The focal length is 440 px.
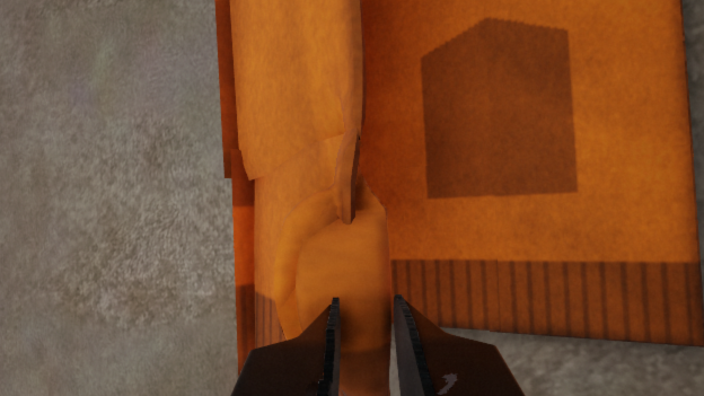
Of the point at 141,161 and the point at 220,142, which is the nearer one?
the point at 220,142

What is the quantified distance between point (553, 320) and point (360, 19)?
0.15m

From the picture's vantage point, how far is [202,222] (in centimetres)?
27.6

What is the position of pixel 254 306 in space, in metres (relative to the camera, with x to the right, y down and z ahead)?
(-0.036, 0.040, 0.165)

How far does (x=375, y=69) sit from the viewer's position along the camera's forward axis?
223 mm

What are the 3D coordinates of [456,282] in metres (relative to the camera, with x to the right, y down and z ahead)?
(0.048, 0.039, 0.204)

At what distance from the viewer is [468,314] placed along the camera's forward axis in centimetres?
20.2

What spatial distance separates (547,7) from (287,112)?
128 millimetres

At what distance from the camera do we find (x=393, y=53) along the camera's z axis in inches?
8.61

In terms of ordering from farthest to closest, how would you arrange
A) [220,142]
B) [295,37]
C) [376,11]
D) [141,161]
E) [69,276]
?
[69,276] > [141,161] > [220,142] > [376,11] > [295,37]

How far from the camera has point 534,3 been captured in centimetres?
19.2

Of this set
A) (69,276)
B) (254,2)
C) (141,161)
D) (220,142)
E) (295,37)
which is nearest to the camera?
(295,37)

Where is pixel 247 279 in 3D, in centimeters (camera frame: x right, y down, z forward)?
(-3.8, 3.0, 16.3)

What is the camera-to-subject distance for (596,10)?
18.2 cm

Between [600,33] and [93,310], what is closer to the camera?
[600,33]

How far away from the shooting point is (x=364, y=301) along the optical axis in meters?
0.09

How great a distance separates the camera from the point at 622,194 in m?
0.18

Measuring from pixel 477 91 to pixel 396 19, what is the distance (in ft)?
0.18

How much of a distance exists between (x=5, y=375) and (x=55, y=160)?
182 millimetres

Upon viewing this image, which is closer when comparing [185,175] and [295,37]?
[295,37]

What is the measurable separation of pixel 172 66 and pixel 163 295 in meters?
0.15

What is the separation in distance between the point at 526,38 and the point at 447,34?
0.04 m

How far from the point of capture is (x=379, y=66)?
222 mm
